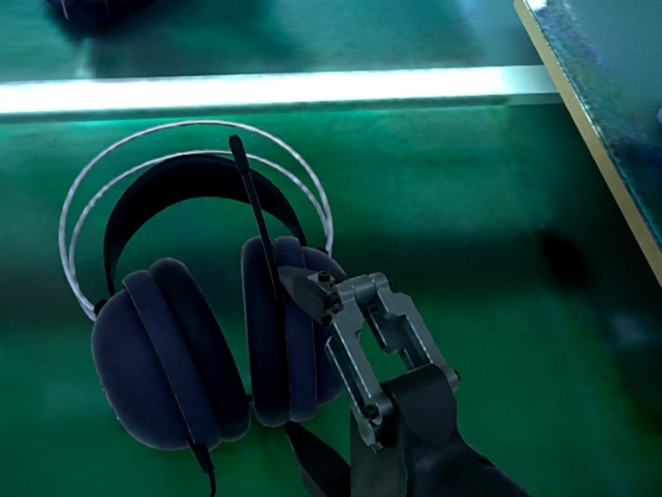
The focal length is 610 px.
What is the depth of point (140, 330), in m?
0.29
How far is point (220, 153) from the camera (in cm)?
44.4
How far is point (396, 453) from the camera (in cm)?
22.1
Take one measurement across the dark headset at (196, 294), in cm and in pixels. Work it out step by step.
True size ~ 12.9 cm
Opposite edges: (93, 327), (331, 252)
Size in the image = sqrt((331 - 93)**2 + (327 - 252)**2) = 250 px
